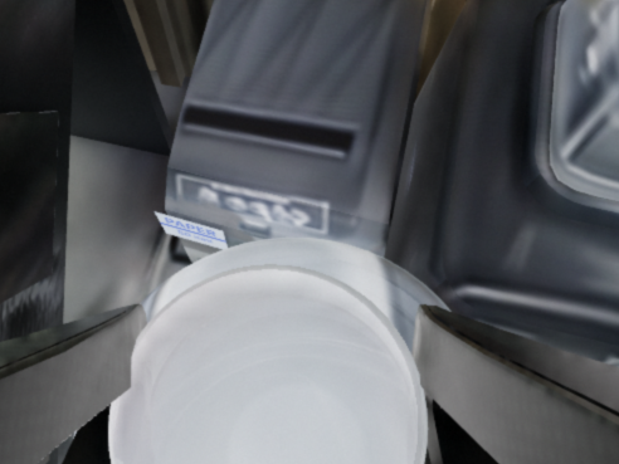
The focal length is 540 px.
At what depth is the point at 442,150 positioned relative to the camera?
0.772 ft

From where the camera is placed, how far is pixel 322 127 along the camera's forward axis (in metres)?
0.271

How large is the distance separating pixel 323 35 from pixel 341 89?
0.121 feet

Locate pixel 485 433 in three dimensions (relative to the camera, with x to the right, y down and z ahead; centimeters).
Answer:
(1.6, 1.8, 4.9)

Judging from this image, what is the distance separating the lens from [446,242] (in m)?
0.207

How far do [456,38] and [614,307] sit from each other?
147 mm

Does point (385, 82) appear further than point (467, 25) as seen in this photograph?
Yes

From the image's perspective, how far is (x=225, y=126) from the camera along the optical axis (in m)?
0.270

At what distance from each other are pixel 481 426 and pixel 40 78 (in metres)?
0.208

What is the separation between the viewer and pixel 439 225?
21.3 centimetres

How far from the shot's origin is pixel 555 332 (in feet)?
0.639

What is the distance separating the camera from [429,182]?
24.4cm

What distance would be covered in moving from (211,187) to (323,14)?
0.384ft

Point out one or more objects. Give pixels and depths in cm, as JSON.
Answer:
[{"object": "dark grey receipt printer", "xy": [323, 106], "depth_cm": 27.6}]

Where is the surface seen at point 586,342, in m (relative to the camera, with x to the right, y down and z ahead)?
(0.098, 0.039, 0.195)

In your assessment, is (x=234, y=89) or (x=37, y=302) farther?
(x=234, y=89)

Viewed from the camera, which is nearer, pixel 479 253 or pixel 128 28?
pixel 479 253

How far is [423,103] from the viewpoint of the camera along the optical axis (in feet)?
1.043
